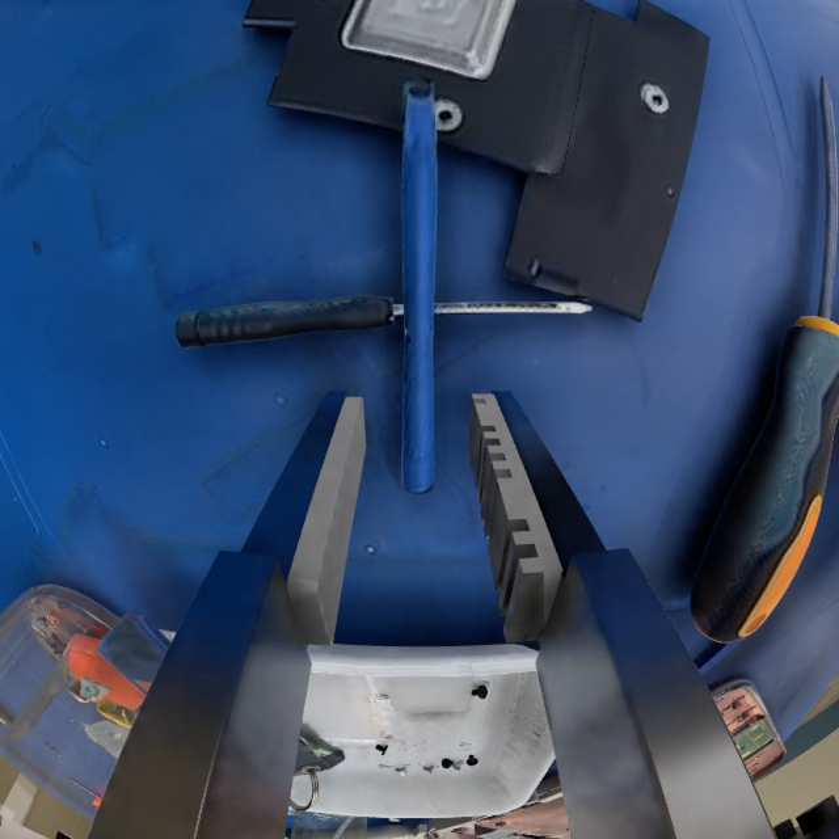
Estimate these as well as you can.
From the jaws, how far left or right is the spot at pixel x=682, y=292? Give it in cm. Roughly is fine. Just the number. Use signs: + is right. 6
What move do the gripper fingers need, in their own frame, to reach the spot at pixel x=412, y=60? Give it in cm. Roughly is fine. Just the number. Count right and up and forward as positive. 0, 7, 1
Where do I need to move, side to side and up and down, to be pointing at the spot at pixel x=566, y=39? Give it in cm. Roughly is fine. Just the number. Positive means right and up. 3, 8
